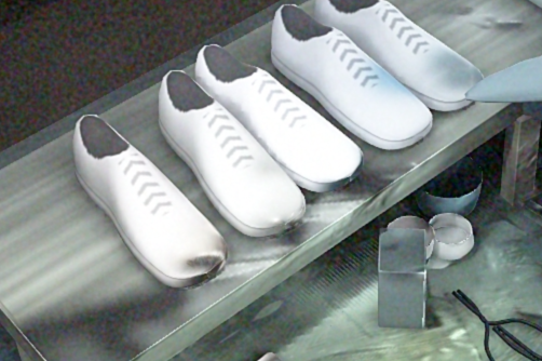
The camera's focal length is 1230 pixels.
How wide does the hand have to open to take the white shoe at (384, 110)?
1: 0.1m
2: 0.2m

1

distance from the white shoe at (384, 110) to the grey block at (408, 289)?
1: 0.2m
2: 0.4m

1

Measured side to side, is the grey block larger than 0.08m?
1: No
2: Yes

1

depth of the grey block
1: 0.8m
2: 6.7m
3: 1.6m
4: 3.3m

3

